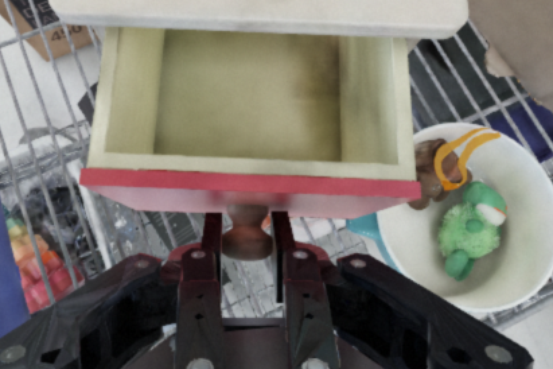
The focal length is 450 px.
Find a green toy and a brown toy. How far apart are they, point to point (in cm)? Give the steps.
Green toy: pixel (485, 206), depth ≈ 33.0 cm
Brown toy: pixel (435, 158), depth ≈ 33.8 cm
Gap in the image plane ≈ 4.8 cm
Depth gap = 33.8 - 33.0 = 0.8 cm
Straight-line distance = √(gap in the image plane² + depth gap²) = √(4.8² + 0.8²) = 4.9 cm
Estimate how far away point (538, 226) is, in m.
0.317
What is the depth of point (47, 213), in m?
0.818
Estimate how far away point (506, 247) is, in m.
0.346
